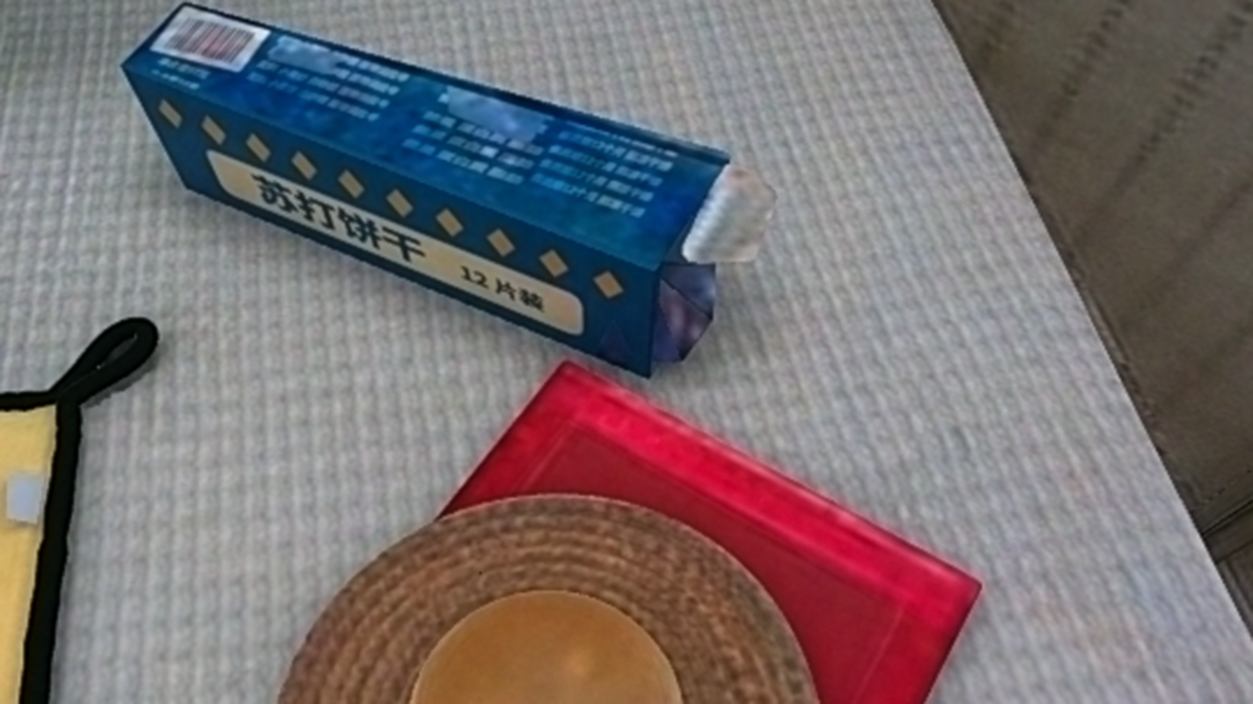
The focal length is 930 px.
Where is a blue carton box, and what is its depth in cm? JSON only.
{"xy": [524, 244], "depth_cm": 30.3}
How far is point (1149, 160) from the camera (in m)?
0.635
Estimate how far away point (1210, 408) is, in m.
0.738
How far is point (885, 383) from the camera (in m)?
0.330
